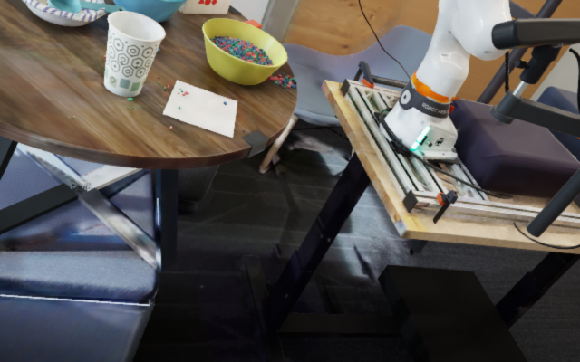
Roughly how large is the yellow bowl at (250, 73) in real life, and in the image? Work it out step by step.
Real size ≈ 15.1 cm
Opposite edges: (204, 34), (275, 70)
Size in pixels = √((275 - 204)² + (70 - 34)²) = 80 px
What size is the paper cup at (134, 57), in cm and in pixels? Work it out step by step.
Real size ≈ 13.4 cm
Opposite edges: (132, 96), (137, 13)
Size in pixels = √((137 - 132)² + (96 - 13)²) = 83 px
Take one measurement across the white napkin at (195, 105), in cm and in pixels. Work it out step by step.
Real size ≈ 11.9 cm
Opposite edges: (169, 96), (234, 119)
Size in pixels = √((234 - 169)² + (119 - 96)²) = 69 px
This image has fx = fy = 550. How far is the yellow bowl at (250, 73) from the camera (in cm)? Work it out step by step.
Distance from the camera = focal length · real size / size in pixels = 550 · 15.1 / 80 = 103.8 cm
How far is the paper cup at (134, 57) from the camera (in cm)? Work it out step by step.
Distance from the camera = focal length · real size / size in pixels = 550 · 13.4 / 83 = 88.8 cm
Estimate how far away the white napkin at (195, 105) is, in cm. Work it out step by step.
Distance from the camera = focal length · real size / size in pixels = 550 · 11.9 / 69 = 94.9 cm
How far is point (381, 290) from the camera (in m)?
2.40
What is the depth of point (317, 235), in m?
1.62
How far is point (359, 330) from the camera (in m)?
1.99
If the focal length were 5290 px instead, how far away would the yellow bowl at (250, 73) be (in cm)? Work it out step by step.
Distance from the camera = focal length · real size / size in pixels = 5290 · 15.1 / 80 = 998.5 cm
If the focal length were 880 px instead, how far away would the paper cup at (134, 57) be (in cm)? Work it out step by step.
Distance from the camera = focal length · real size / size in pixels = 880 · 13.4 / 83 = 142.1 cm
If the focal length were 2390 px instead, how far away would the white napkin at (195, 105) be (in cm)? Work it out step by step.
Distance from the camera = focal length · real size / size in pixels = 2390 · 11.9 / 69 = 412.2 cm
